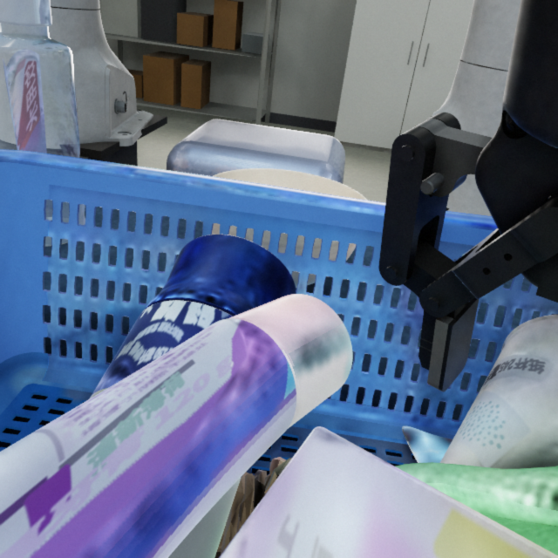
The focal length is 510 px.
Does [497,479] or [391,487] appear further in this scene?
[497,479]

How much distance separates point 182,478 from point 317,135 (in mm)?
647

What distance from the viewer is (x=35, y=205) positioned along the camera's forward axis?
23.2 centimetres

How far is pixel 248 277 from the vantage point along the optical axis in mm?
172

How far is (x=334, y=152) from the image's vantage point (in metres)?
0.638

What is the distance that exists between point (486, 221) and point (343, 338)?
4.60 inches

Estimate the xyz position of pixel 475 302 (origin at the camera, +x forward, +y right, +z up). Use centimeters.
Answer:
(19.8, 7.6, -0.9)

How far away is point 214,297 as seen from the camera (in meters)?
0.160

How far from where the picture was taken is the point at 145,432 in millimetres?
90

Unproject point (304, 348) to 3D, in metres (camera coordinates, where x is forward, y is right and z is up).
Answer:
(0.125, 0.006, -0.017)

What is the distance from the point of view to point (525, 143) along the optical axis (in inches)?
5.49

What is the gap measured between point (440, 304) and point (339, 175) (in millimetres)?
423

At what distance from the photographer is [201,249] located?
0.179 meters

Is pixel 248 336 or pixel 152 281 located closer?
pixel 248 336

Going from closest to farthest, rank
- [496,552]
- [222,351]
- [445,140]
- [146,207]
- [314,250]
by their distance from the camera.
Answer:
1. [496,552]
2. [222,351]
3. [445,140]
4. [146,207]
5. [314,250]

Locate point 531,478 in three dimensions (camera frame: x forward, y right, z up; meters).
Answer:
(0.118, 0.058, -0.046)

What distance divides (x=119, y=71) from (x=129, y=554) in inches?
25.22

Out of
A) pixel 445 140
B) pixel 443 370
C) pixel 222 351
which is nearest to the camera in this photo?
pixel 222 351

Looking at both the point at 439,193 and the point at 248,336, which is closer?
the point at 248,336

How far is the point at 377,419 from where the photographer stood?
0.246m

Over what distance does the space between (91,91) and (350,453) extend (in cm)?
57.1

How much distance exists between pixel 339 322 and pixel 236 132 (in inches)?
21.74

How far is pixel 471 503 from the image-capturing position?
0.122 metres
